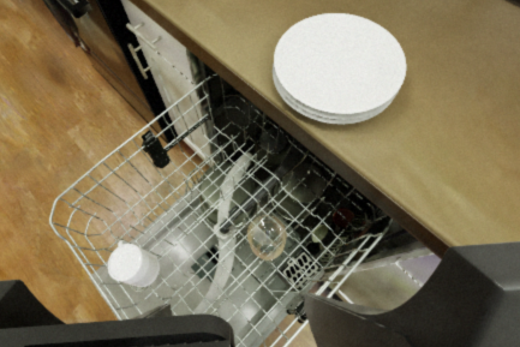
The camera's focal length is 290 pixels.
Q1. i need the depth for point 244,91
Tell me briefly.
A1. About 20.9 inches.

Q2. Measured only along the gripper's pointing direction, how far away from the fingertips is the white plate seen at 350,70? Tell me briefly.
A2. About 14.9 inches.

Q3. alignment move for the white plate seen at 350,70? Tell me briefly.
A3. I'd say 8.1 inches to the right and 3.3 inches up.

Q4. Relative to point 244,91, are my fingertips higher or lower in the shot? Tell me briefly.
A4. In the shot, the fingertips appear lower than point 244,91.

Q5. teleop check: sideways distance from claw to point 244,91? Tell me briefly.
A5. Best guess: 1.6 inches to the right.

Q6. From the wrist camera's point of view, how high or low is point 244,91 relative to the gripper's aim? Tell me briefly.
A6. 1.6 inches up.

